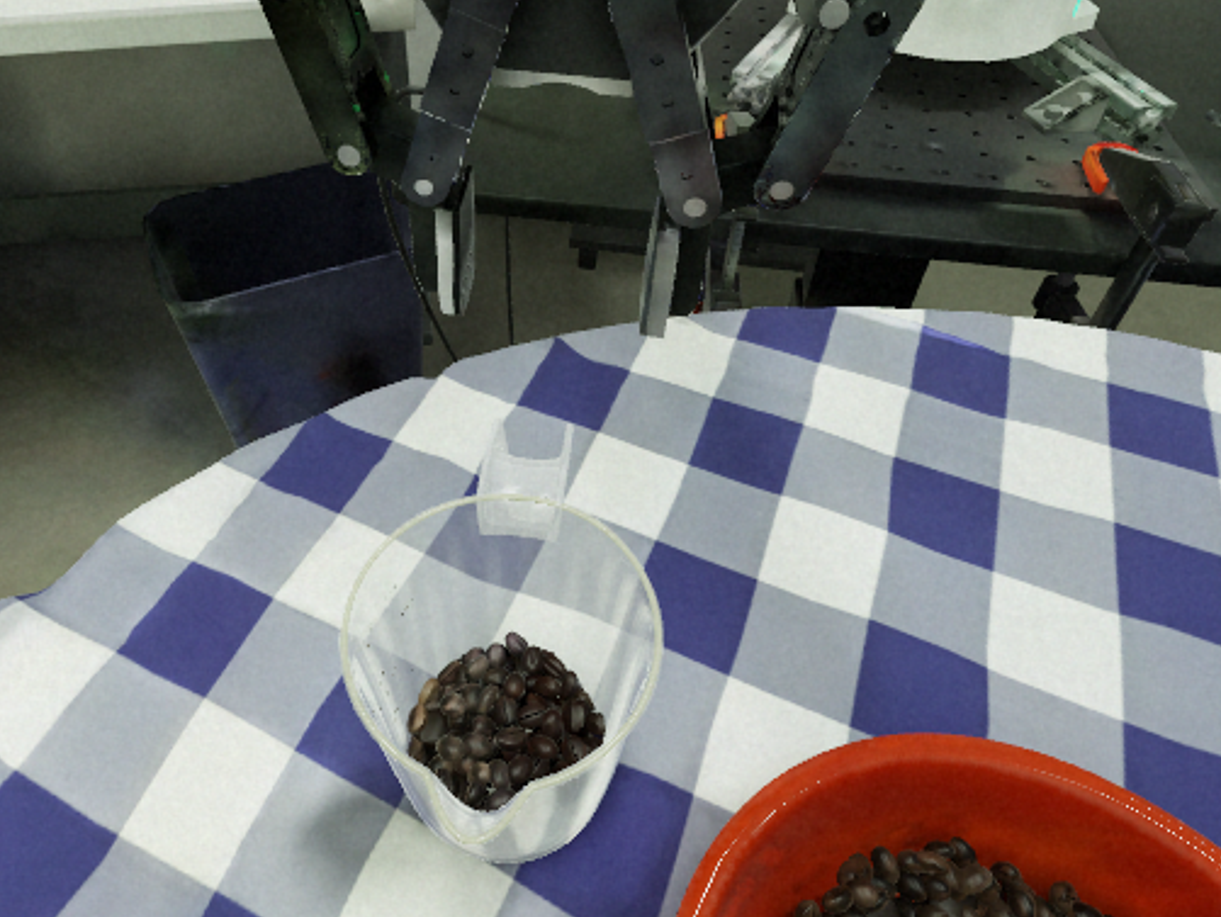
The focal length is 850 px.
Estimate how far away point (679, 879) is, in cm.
25.2
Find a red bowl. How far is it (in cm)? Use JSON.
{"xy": [918, 803], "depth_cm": 23.1}
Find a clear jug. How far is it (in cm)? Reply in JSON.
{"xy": [451, 572], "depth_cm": 26.4}
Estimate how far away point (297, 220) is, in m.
1.214
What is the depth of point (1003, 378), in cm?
39.8
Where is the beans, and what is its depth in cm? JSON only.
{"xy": [504, 733], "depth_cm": 25.7}
